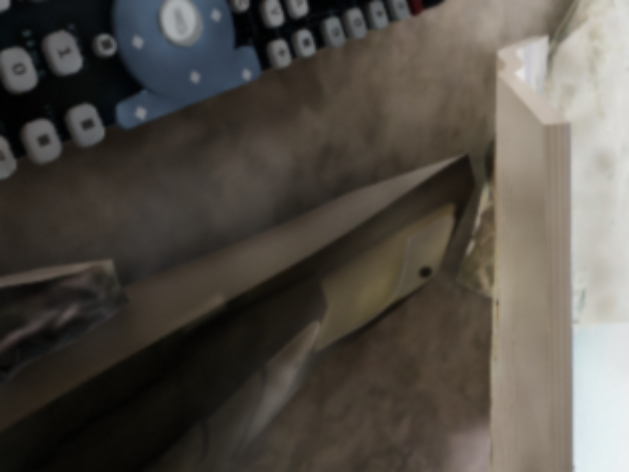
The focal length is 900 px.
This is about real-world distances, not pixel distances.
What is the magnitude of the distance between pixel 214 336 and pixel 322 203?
0.305ft

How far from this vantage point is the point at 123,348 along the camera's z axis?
174 millimetres

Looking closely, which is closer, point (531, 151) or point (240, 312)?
point (531, 151)

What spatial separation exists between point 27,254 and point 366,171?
0.374ft

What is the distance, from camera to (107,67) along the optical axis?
18.5 centimetres

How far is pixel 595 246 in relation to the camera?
35.7cm

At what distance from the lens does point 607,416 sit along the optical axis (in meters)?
0.418

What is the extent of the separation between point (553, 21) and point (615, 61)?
3.2 cm

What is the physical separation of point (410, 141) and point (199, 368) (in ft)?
0.447

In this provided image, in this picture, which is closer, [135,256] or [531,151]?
[531,151]

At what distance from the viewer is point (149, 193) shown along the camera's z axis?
22.9cm

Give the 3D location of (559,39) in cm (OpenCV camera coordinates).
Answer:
(9.2, -7.4, 33.5)

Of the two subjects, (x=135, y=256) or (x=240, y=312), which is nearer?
(x=240, y=312)

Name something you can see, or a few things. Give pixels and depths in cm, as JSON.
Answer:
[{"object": "book", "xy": [525, 364], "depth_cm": 15.6}]

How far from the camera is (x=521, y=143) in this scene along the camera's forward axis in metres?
0.148

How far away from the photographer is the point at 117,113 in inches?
7.19

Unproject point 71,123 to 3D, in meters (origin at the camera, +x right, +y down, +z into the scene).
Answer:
(-0.047, -0.022, 0.176)

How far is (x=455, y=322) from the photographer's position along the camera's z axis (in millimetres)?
327
